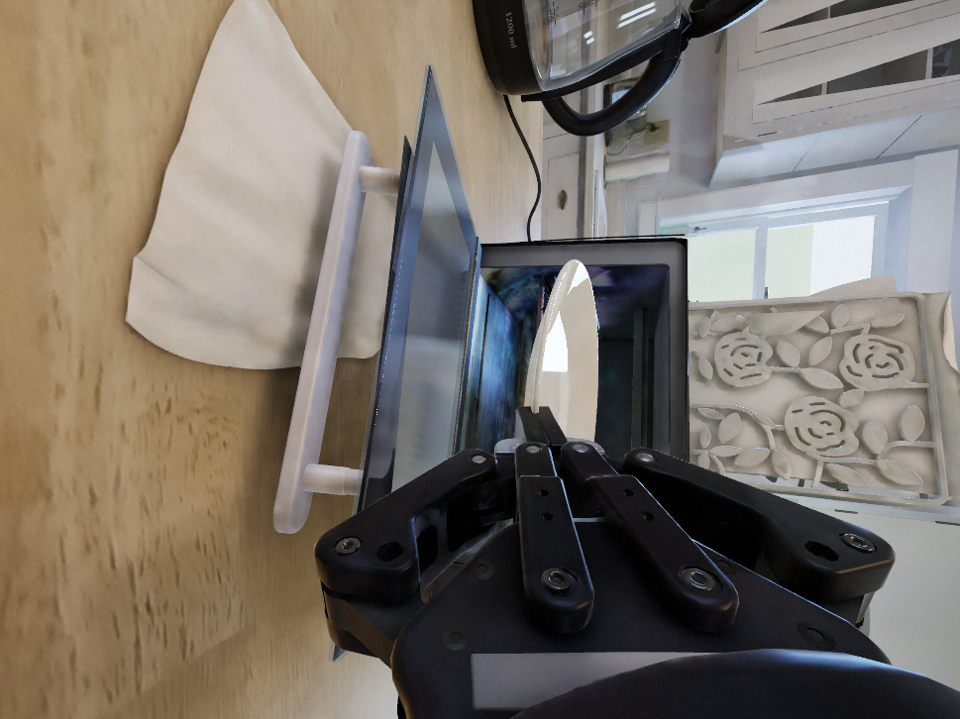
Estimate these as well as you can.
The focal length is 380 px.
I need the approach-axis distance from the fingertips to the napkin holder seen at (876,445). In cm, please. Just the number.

8.8

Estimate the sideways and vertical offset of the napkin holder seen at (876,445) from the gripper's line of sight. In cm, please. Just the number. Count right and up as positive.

(+26.5, -5.5)

